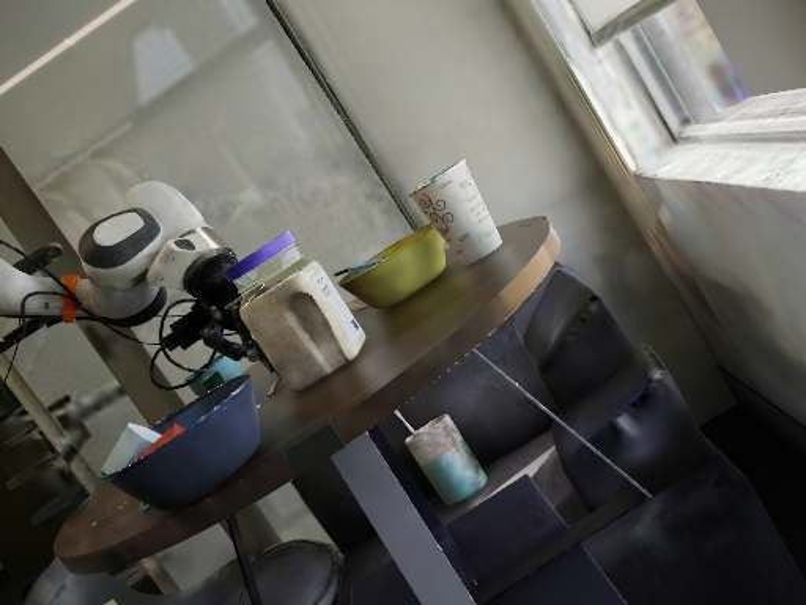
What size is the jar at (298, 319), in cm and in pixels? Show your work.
Real size ≈ 15.1 cm
Edges: (262, 263), (332, 371)
Size in pixels = √((332 − 262)² + (371 − 263)²) = 129 px
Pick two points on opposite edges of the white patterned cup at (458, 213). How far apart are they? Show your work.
Real size ≈ 12.4 cm
Edges: (436, 176), (484, 254)
Size in pixels = √((484 − 436)² + (254 − 176)²) = 92 px
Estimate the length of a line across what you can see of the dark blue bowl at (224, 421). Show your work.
Real size ≈ 14.4 cm
Edges: (129, 495), (256, 406)
Size in pixels = √((256 − 129)² + (495 − 406)²) = 155 px
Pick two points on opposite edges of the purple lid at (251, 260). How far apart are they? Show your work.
Real size ≈ 9.0 cm
Edges: (226, 277), (291, 236)
Size in pixels = √((291 − 226)² + (277 − 236)²) = 77 px
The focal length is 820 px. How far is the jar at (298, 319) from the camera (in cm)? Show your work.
Depth = focal length × real size ÷ size in pixels = 820 × 15.1 ÷ 129 = 96.0 cm
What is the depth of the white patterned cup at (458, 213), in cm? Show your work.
Depth = focal length × real size ÷ size in pixels = 820 × 12.4 ÷ 92 = 110.5 cm
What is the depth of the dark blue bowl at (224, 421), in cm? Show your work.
Depth = focal length × real size ÷ size in pixels = 820 × 14.4 ÷ 155 = 76.2 cm
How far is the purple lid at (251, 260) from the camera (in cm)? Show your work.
Depth = focal length × real size ÷ size in pixels = 820 × 9.0 ÷ 77 = 95.8 cm
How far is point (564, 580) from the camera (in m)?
1.113
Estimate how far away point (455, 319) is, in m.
0.854
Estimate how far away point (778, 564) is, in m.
1.546
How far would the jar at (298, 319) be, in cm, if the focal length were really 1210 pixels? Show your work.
Depth = focal length × real size ÷ size in pixels = 1210 × 15.1 ÷ 129 = 141.6 cm
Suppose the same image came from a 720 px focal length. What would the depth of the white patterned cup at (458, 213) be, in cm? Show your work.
Depth = focal length × real size ÷ size in pixels = 720 × 12.4 ÷ 92 = 97.0 cm
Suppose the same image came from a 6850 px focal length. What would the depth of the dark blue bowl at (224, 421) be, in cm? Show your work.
Depth = focal length × real size ÷ size in pixels = 6850 × 14.4 ÷ 155 = 636.4 cm
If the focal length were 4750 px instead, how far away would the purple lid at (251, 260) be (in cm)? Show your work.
Depth = focal length × real size ÷ size in pixels = 4750 × 9.0 ÷ 77 = 555.2 cm
